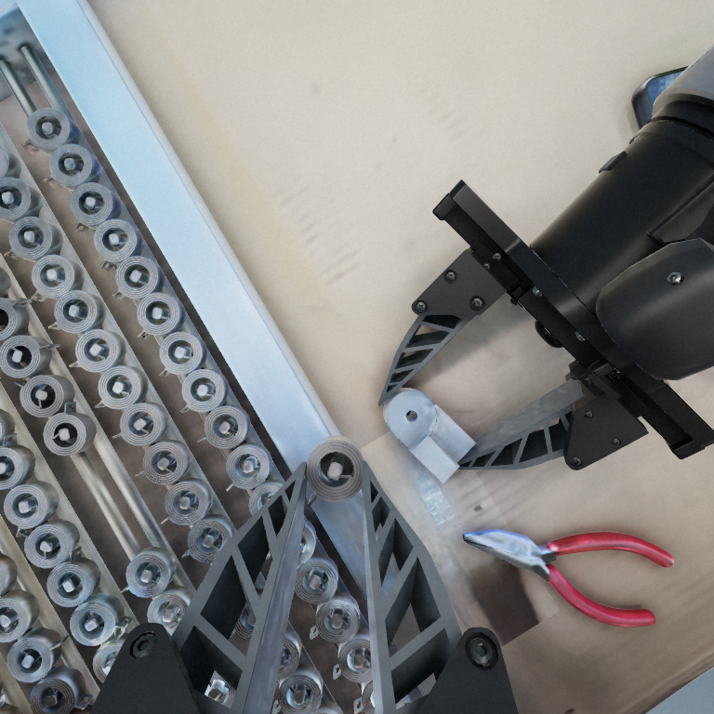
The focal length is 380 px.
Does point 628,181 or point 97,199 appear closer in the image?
point 628,181

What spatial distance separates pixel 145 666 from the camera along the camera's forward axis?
0.227 feet

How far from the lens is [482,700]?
6.5 centimetres

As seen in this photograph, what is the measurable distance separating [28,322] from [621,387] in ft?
0.913

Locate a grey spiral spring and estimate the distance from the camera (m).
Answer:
[336, 478], 0.130 m

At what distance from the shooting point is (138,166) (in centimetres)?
18.1

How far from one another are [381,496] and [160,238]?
15.4cm

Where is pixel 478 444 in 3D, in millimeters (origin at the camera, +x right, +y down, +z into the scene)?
(62, 45, 196)

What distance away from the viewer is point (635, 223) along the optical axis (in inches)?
4.76

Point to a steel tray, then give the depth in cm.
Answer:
(262, 361), 18.0 cm

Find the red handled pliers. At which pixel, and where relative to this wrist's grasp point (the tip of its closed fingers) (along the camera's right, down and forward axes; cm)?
[512,548], offset (9.2, 6.1, 7.0)

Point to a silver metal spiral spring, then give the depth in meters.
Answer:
[60,593], 0.188 meters

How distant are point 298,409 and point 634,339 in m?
0.131

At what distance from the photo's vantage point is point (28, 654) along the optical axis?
18.6 cm

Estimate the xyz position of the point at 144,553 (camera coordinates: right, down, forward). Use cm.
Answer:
(-10.4, 9.6, 18.8)

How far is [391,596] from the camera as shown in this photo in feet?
0.283

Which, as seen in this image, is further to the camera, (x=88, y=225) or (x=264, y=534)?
(x=88, y=225)

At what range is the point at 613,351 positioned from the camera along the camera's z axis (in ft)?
0.430

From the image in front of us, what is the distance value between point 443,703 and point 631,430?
0.426 feet

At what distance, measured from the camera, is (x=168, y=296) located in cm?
19.1

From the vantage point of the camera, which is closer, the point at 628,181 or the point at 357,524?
the point at 628,181
